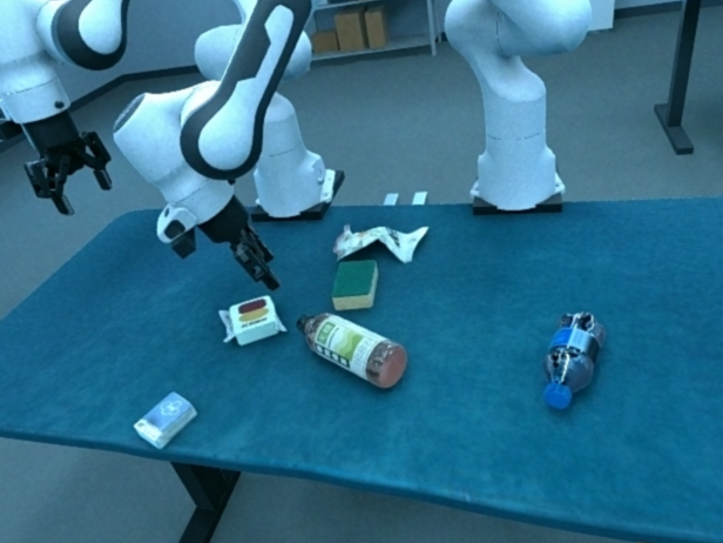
How far does the camera sit from the point at (76, 265)? [cm] Use a full sentence.
The point at (76, 265) lies at roughly 124.6 cm from the camera.

Has the drink bottle @ (329, 334) got more than 170 cm of space between it and the camera? Answer yes or no.
No.

Estimate the distance that separates the white snack packet @ (245, 323) and the drink bottle @ (329, 334). [cm] Use a full sentence.
The white snack packet @ (245, 323) and the drink bottle @ (329, 334) are 17.8 cm apart.

How far is the point at (427, 220) to the point at (522, 292)? [cm] Use a full sentence.
From the point at (427, 220) to the point at (522, 292) it is 30.5 cm.

Of the point at (494, 212) and the point at (522, 292), which sits deeper in the scene? Use a full sentence.
Seen from the camera, of the point at (494, 212) and the point at (522, 292) the further one is the point at (494, 212).

110 cm — is the white snack packet @ (245, 323) closer than that to the camera? Answer yes or no.
Yes.

Work out whether the point at (427, 220) or the point at (65, 366) is the more distant one. Use a full sentence.
Between the point at (427, 220) and the point at (65, 366), the one lying at greater depth is the point at (427, 220).

